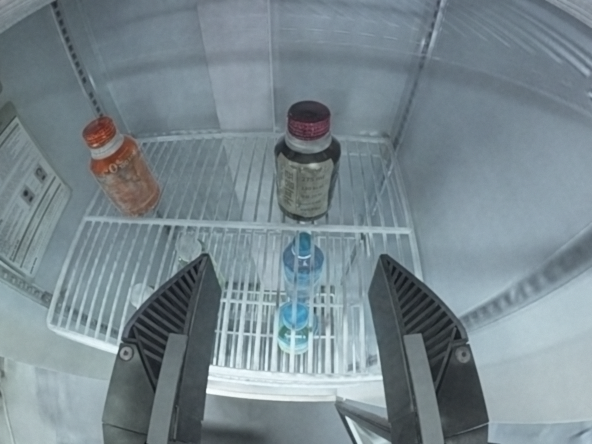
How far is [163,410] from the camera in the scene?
0.057 meters

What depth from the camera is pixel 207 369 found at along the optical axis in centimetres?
9.0

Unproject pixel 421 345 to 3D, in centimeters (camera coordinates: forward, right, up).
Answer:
(7.3, 3.9, -3.8)

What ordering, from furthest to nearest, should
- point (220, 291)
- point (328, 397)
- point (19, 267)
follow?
point (328, 397)
point (19, 267)
point (220, 291)

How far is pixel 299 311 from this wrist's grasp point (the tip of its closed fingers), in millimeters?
235

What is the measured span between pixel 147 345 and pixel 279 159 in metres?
0.203

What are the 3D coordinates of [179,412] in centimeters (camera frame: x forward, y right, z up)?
(5.9, -3.2, -5.3)

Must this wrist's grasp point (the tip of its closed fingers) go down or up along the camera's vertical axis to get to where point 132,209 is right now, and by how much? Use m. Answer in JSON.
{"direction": "up", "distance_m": 0.033}

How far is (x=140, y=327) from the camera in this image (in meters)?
0.078

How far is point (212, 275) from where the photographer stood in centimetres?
10.7

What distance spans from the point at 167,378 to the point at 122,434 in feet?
0.077

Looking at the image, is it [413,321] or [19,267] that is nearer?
[413,321]

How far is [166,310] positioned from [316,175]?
0.184 meters

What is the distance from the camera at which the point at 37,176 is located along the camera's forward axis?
22.9 centimetres

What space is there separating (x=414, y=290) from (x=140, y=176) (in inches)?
11.85

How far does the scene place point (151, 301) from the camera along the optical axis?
3.38 inches

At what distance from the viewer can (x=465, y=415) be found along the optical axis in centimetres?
5.5

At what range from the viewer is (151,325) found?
3.15 inches

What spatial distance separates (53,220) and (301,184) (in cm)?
32.3

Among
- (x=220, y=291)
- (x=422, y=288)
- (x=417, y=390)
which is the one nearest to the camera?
(x=417, y=390)

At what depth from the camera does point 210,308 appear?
10.3cm

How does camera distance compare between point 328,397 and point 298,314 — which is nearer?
point 298,314

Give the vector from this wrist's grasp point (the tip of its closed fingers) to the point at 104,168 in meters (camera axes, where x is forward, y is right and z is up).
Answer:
(0.123, -0.201, 0.074)

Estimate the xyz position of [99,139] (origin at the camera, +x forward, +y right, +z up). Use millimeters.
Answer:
(223, -199, 84)

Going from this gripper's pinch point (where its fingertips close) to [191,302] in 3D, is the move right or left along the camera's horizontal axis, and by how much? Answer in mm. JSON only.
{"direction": "left", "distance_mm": 35}

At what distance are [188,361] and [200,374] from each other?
13 millimetres

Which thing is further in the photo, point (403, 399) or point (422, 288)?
point (422, 288)
